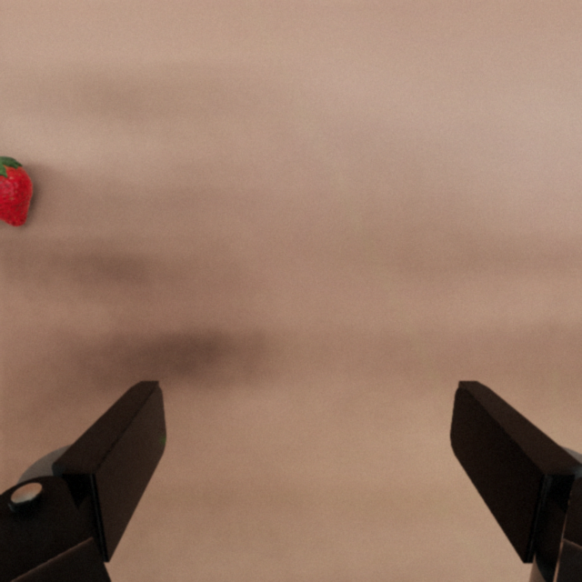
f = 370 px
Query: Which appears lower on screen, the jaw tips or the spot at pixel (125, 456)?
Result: The spot at pixel (125, 456).
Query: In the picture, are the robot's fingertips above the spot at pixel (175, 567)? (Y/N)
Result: Y.
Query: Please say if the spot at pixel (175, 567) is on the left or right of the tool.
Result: left
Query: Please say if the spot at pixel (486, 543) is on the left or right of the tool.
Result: right
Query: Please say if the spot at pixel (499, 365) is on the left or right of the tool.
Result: right
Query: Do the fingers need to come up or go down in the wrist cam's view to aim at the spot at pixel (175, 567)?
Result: down
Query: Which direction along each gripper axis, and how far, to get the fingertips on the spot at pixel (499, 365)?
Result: 14.5 centimeters to the right; 5.4 centimeters down; 13.0 centimeters forward.
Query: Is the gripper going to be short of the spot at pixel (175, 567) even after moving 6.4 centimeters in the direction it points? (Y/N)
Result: Y.
